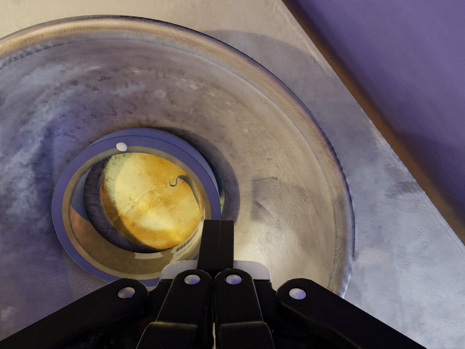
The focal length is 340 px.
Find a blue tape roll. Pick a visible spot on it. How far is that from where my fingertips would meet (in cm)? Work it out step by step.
Where the fingertips would meet: at (219, 240), depth ≈ 14.7 cm
Blue tape roll: at (125, 265), depth ≈ 21.1 cm
Ahead = object depth − fingertip depth = 21.1 − 14.7 = 6.4 cm
Right of the fingertips ≈ -6.1 cm
Down from the fingertips ≈ 2.8 cm
Straight-line distance = √(ahead² + right² + down²) = √(6.4² + (-6.1)² + 2.8²) = 9.3 cm
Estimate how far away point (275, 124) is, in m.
0.17
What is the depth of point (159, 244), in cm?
23.3
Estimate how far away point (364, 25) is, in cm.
16.0
